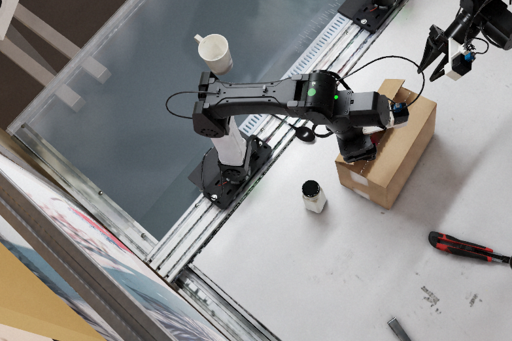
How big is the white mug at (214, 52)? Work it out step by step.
Actual size: about 11.5 cm
Opposite edges: (209, 35), (221, 75)
Size in the image = sqrt((221 - 209)^2 + (75 - 35)^2) = 42 px
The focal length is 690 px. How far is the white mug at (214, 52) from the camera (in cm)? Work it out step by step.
Depth = focal length * actual size / size in the image = 690 * 11.5 / 42 = 188.9 cm
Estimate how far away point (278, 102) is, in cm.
123.8
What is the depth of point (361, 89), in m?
1.78
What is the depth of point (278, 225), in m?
1.67
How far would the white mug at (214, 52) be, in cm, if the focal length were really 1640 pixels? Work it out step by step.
Depth = focal length * actual size / size in the image = 1640 * 11.5 / 42 = 449.0 cm
